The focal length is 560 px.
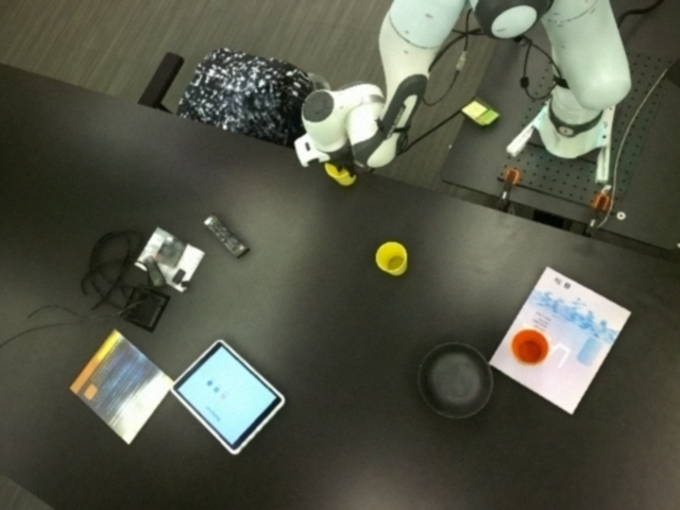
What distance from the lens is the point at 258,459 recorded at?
144.5cm

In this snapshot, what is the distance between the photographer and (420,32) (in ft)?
3.041

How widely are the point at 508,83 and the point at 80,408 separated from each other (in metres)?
1.531

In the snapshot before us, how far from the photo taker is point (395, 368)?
4.663 feet

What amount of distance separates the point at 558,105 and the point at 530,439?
763mm

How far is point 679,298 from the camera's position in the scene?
1298 millimetres

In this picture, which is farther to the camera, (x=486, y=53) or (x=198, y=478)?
(x=486, y=53)

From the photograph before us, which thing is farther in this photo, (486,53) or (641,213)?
(486,53)

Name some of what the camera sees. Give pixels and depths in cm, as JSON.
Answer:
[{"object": "white paper", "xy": [189, 254], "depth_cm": 167.8}, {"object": "leaflet", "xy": [121, 400], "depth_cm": 159.3}, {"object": "white tablet", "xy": [214, 384], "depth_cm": 147.7}, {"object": "remote control", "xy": [223, 231], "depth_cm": 164.8}, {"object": "white book", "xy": [582, 312], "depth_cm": 132.5}]

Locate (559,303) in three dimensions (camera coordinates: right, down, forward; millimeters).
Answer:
(527, 116, 1344)

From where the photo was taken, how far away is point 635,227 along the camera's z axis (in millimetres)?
1347

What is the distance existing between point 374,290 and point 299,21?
180.7 cm

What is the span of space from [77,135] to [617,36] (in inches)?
66.68

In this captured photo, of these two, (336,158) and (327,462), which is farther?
(327,462)

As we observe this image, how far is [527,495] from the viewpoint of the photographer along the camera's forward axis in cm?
126.1

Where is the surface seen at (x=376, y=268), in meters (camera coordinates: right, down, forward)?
(0.099, 0.036, 1.513)

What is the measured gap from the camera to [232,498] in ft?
4.701

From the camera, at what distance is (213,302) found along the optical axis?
161.3 centimetres
